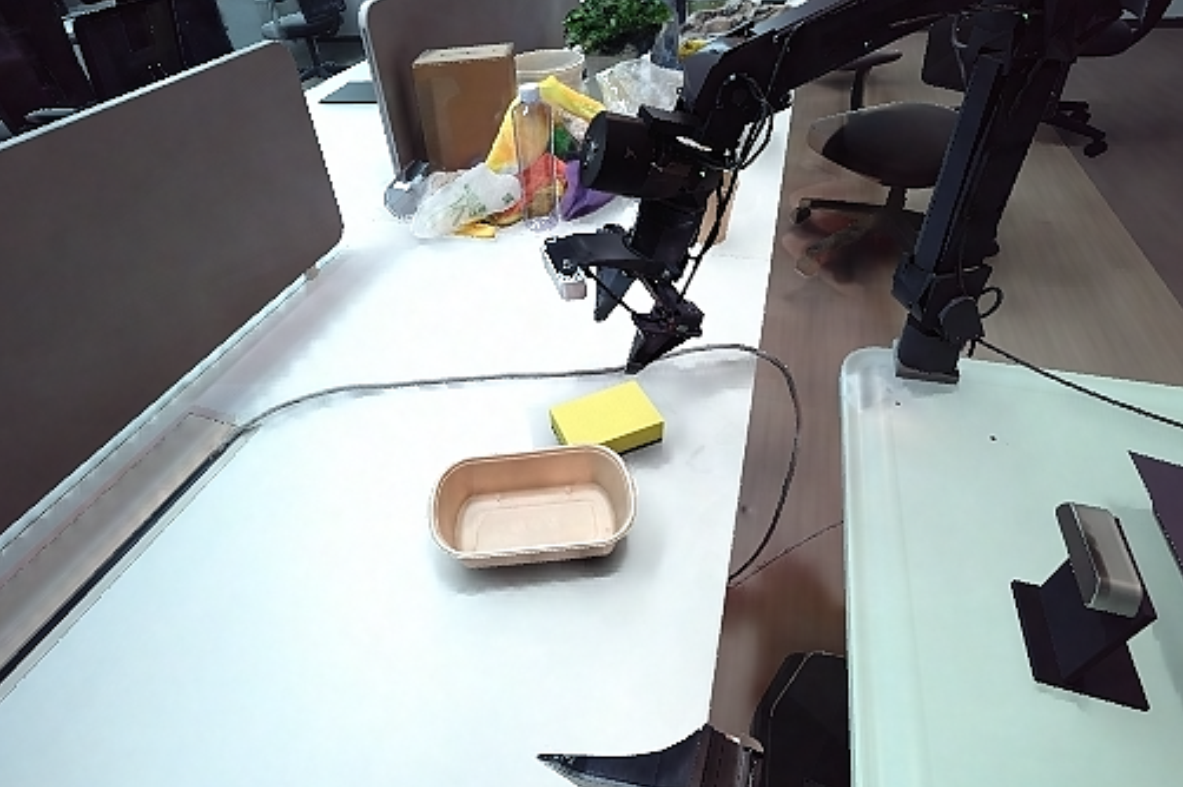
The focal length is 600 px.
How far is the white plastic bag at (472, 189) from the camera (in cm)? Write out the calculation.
Actual size ≈ 17.5 cm
Edge pixels: (415, 214), (508, 174)
Apparent size = √((508 − 415)² + (214 − 174)²) = 101 px
Depth = focal length × actual size / apparent size = 600 × 17.5 / 101 = 104.0 cm
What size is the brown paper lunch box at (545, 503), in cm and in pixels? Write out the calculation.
Actual size ≈ 19.3 cm
Edge pixels: (426, 515), (638, 494)
Apparent size = √((638 − 426)² + (515 − 494)²) = 213 px
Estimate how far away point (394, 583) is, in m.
0.553
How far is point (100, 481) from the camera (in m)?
0.689
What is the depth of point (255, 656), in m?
0.513
